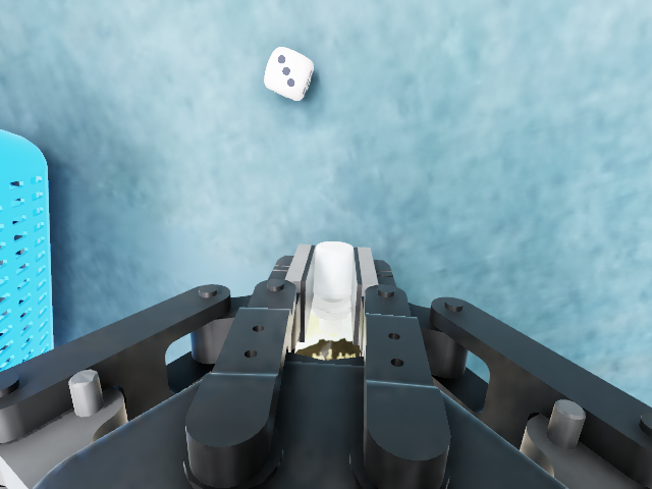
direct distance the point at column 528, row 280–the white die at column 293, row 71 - 0.15m
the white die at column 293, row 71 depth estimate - 0.17m
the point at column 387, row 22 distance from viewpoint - 0.18m
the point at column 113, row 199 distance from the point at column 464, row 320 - 0.18m
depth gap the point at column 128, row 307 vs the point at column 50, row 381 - 0.14m
